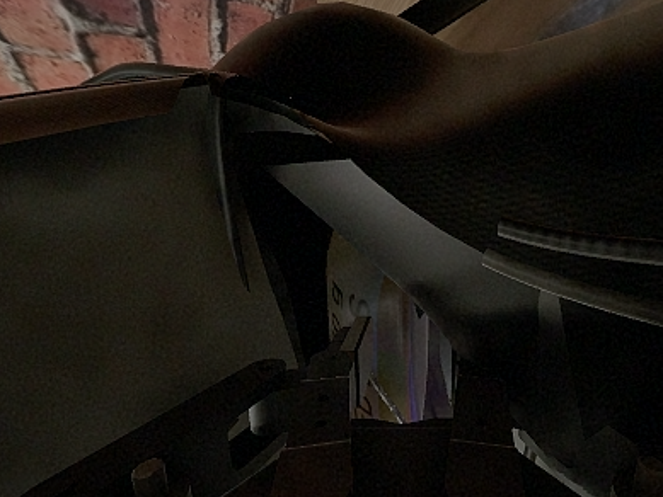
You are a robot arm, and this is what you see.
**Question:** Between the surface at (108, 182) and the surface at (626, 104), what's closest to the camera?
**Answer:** The surface at (626, 104).

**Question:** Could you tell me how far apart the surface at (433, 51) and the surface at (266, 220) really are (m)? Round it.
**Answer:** 0.21 meters.

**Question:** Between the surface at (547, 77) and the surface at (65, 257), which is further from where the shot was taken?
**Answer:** The surface at (65, 257).

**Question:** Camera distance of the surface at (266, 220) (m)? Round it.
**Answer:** 0.31 meters.

